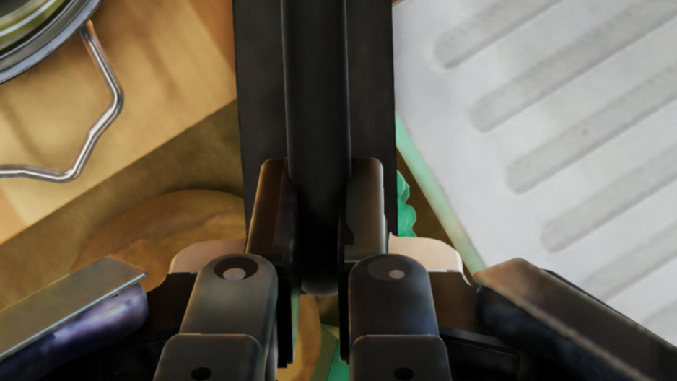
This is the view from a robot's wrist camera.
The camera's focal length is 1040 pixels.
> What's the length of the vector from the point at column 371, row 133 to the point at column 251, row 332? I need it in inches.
approx. 3.9in
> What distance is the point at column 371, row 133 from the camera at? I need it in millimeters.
approx. 231mm
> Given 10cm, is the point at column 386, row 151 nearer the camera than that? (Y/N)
N
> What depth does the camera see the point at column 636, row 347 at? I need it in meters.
approx. 0.132m
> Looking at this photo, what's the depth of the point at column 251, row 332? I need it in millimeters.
approx. 138mm
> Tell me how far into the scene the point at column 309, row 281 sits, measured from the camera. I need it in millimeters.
approx. 192mm
